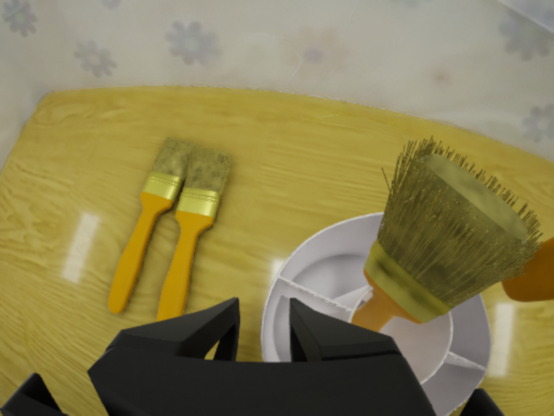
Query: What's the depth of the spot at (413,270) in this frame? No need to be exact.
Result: 0.08 metres
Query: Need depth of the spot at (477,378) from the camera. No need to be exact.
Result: 0.10 metres
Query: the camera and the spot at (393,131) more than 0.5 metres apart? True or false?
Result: false
